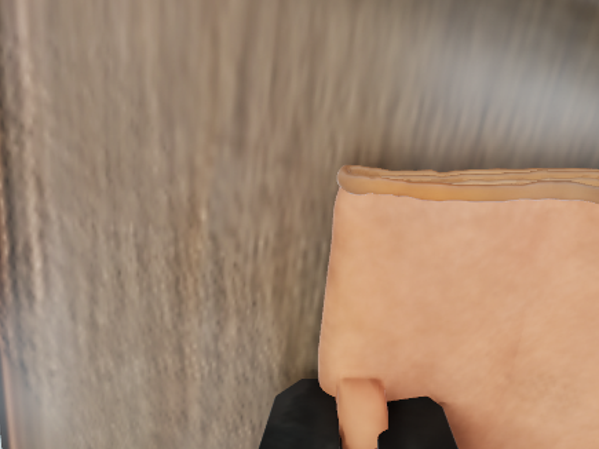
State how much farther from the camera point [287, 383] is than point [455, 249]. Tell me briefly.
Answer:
Close to 0.027 m.
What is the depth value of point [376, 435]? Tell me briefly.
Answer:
Roughly 0.127 m from the viewpoint.
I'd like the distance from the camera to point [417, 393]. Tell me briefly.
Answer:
Estimated at 0.136 m.
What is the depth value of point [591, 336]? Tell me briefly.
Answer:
Maybe 0.136 m.
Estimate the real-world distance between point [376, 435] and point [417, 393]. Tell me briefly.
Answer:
Straight line: 0.013 m.
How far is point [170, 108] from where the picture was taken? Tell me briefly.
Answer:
Roughly 0.124 m.
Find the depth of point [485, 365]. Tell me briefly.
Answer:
About 0.135 m.
